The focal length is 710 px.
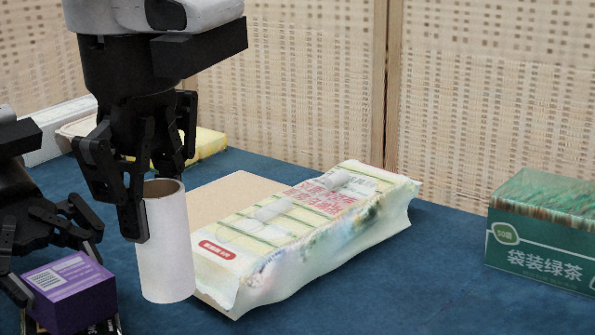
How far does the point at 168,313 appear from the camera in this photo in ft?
2.601

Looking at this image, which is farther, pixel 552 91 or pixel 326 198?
pixel 552 91

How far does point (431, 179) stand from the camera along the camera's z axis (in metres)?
1.467

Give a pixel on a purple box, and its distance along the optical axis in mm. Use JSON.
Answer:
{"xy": [66, 298], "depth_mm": 660}

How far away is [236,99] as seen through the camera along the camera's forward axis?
1623mm

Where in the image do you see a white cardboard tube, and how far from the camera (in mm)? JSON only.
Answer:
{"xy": [173, 272], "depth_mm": 590}

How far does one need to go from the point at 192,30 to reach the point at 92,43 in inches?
3.35

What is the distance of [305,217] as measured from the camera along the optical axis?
83.9 cm

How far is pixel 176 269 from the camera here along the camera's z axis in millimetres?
590

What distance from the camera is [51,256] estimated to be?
91.6 centimetres

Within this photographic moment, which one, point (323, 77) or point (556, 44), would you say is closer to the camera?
point (556, 44)

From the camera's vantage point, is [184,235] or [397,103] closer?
[184,235]

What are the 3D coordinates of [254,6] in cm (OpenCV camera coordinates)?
(-9.3, -34.4, 151.9)

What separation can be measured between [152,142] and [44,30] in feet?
3.165

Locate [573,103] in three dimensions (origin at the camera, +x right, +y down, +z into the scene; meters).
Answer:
(0.481, -0.111, 1.235)

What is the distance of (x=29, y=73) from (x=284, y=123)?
545mm

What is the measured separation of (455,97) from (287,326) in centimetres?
75.3

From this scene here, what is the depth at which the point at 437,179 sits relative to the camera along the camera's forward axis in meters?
1.459

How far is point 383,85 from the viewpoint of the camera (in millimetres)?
1464
